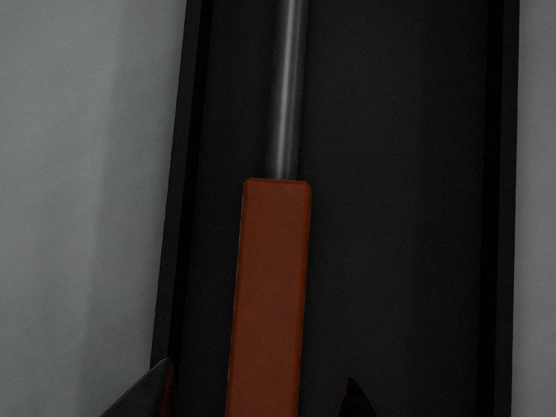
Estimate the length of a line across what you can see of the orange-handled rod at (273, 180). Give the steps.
Physical size: about 1.4 cm
Edges: (248, 178), (306, 183)
Size in the image = sqrt((306 - 248)^2 + (183 - 178)^2) = 58 px
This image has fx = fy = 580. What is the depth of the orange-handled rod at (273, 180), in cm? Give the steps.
Distance = focal length * physical size / size in the image = 580 * 1.4 / 58 = 14.0 cm
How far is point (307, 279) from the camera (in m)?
0.15
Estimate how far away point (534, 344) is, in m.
0.15
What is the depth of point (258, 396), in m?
0.13
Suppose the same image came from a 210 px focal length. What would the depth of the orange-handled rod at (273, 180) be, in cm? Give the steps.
Distance = focal length * physical size / size in the image = 210 * 1.4 / 58 = 5.1 cm
